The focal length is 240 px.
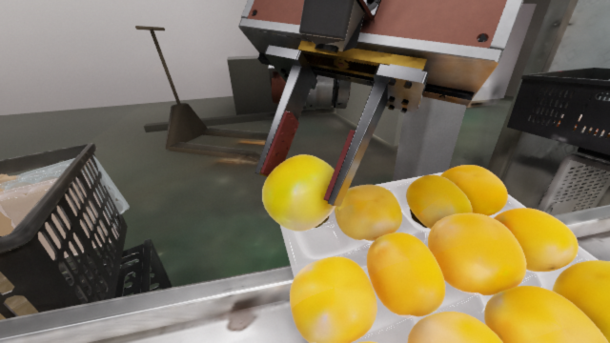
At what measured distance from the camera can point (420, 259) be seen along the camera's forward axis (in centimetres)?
14.1

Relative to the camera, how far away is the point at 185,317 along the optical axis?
0.173m

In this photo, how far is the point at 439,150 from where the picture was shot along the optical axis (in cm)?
82.5

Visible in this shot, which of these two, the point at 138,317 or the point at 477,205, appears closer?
the point at 138,317

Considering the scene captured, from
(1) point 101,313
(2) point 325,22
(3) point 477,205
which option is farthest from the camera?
(3) point 477,205

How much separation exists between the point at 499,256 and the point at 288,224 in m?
0.127

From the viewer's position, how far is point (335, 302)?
123 mm

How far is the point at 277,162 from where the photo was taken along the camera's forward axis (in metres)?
0.158

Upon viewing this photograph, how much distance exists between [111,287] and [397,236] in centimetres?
67.1

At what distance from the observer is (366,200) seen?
181mm

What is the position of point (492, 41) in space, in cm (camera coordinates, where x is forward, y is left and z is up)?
(10.7, -8.5, 5.9)

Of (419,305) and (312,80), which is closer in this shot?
(419,305)

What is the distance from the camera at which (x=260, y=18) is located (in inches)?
6.04

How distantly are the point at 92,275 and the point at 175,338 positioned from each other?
1.530 feet

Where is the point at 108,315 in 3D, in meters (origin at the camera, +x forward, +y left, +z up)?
(0.161, 0.134, -0.098)

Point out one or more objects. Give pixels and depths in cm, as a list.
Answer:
- black plastic crate [548,104]: 88.9 cm
- yellow fruit [306,205]: 13.5 cm

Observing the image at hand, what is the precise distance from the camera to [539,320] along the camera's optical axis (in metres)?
0.122

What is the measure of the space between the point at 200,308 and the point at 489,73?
0.746 ft
